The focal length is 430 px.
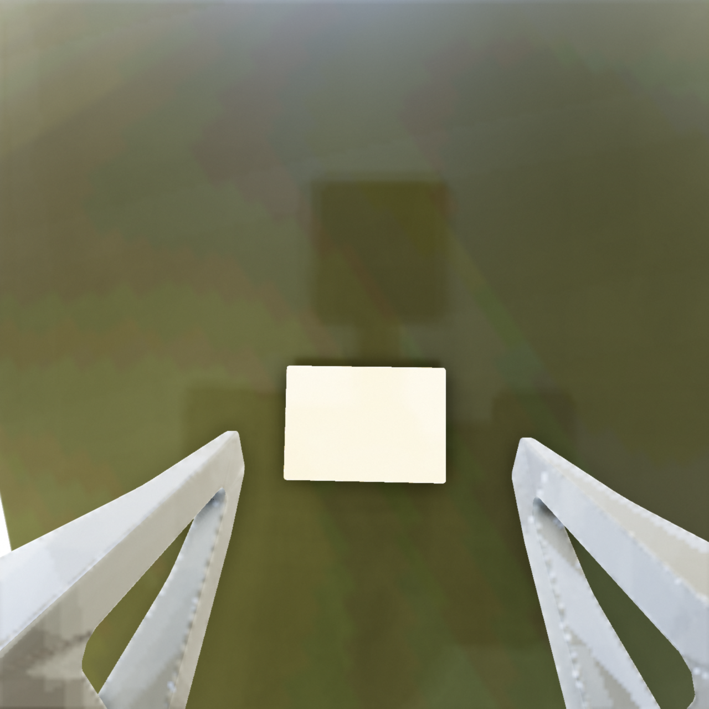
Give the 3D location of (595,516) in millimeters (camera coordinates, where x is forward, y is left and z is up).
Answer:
(74, -42, -28)

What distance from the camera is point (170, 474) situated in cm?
8.5

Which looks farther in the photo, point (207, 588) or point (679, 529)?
point (207, 588)

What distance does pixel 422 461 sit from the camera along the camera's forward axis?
0.126 metres

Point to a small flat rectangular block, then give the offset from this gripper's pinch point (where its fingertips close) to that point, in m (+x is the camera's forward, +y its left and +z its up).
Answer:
(354, 445), offset (0.012, 0.006, -0.001)

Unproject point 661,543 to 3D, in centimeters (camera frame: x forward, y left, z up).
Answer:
(6.3, -4.5, -2.8)

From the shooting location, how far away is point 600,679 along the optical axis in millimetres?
81

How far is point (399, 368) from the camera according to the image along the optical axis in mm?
129

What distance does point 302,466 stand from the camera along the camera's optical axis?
12.7 cm

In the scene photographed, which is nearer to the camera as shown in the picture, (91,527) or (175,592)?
(91,527)

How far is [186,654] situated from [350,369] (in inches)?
3.06

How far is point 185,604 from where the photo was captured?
0.295 ft

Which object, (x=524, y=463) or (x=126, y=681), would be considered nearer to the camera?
(x=126, y=681)

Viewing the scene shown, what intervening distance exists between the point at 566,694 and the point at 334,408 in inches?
3.25

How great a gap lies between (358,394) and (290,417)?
2.1cm

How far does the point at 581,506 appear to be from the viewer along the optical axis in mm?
79

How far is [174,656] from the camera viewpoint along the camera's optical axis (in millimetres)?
84

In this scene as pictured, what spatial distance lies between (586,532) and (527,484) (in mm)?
27
